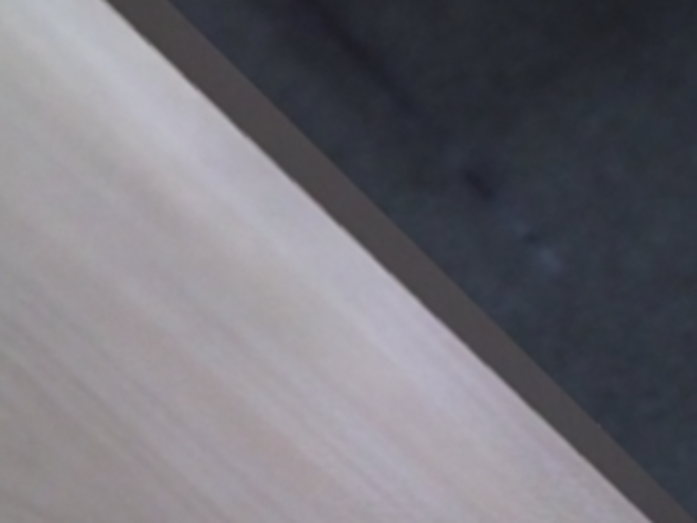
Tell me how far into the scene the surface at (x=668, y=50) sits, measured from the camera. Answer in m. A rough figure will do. It's 0.86 m away.
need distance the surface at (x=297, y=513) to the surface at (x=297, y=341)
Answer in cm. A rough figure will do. Just about 4 cm.
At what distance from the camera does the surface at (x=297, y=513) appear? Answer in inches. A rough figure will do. Looks like 8 in.
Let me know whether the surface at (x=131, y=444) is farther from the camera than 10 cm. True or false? true
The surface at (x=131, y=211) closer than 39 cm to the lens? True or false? true
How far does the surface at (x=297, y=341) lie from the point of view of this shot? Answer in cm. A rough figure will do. Close to 19 cm.
